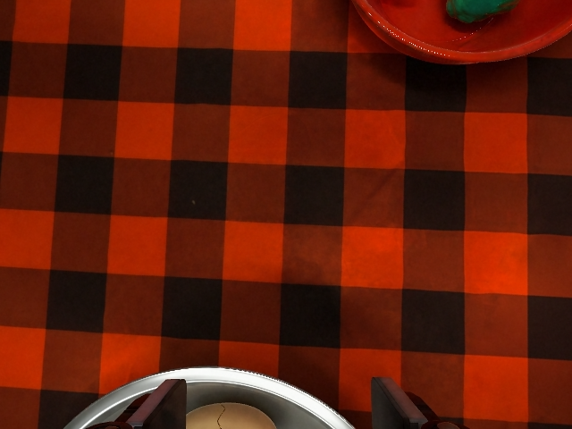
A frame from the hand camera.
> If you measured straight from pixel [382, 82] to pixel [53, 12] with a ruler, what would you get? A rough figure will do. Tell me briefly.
Roughly 24 centimeters.
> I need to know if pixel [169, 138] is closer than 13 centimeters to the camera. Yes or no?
no
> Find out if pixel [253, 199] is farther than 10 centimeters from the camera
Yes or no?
yes
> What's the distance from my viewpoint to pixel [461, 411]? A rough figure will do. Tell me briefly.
25 centimeters.
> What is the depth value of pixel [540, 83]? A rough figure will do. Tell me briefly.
Somewhere near 26 centimeters.
